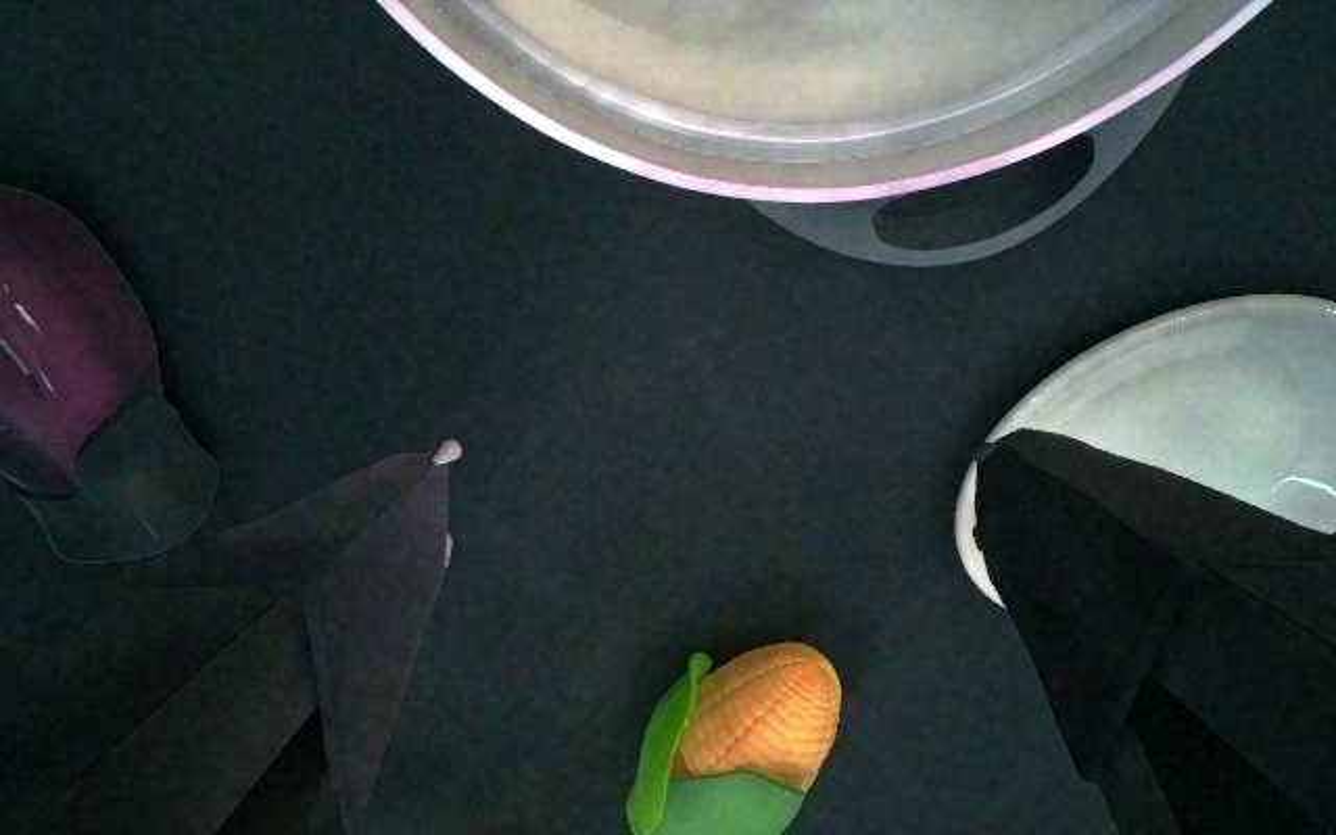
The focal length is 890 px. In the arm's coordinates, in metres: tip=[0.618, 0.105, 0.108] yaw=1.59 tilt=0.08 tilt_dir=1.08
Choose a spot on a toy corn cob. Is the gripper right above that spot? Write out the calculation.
Toy corn cob: at (717, 758)
Spot straight below the gripper: (659, 144)
Error right in the picture ≈ 0.011 m
Error up in the picture ≈ -0.141 m
Picture right, in the arm's axes = (cos(yaw), sin(yaw)) = (cos(1.59), sin(1.59)) = (-0.019, 1.000)
Picture up, in the arm's axes = (-sin(yaw), cos(yaw)) = (-1.000, -0.019)
Move = error right × picture right + error up × picture up = 0.011 × (-0.019, 1.000) + (-0.141) × (-1.000, -0.019) = (0.141, 0.014) m
Goal = tip + move = (0.618, 0.105) + (0.141, 0.014) = (0.759, 0.119) m
Distance to move = √(0.141² + 0.014²) = 0.142 m
Lined up (within 0.02 m)? 0.142 ≥ 0.02, so no
